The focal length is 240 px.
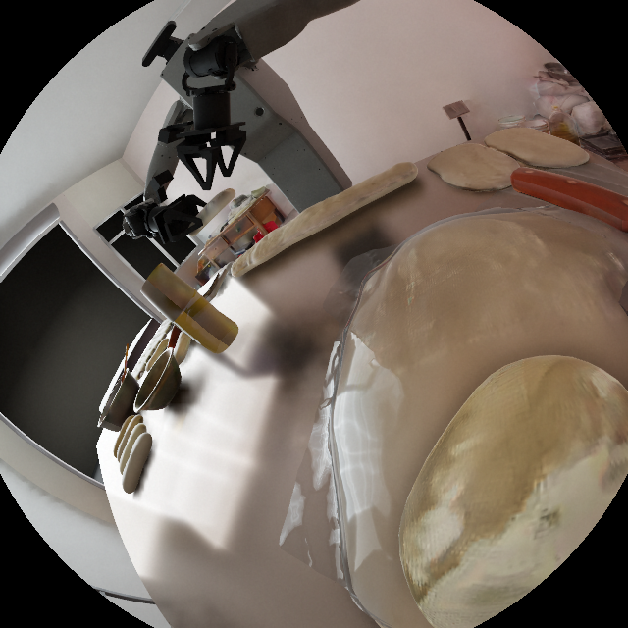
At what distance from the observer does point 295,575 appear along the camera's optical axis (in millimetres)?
94

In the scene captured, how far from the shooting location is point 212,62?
17.3cm

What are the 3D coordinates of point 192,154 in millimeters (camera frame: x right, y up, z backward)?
(-176, 231, -268)

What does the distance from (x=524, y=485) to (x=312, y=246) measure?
17.91 inches

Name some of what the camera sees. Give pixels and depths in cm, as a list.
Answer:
- long cream dough rope (389, 183): 37.3 cm
- yellow oil bottle (162, 295): 30.8 cm
- knife (551, 186): 8.6 cm

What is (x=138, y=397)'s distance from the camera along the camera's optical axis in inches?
16.40

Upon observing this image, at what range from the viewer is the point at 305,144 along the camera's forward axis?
59.7 centimetres

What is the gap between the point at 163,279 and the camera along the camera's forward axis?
30.7 cm

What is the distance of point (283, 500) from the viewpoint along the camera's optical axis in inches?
5.76

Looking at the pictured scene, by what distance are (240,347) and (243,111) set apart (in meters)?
0.635

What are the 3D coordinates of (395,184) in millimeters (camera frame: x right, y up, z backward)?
(146, 229, -373)

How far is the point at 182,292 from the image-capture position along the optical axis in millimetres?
324

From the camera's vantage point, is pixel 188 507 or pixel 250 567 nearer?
pixel 250 567

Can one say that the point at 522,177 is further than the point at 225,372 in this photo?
No

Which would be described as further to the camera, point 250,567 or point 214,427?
point 214,427

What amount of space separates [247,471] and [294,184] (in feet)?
2.518

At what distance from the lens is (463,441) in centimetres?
5.2

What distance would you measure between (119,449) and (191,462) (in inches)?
13.96
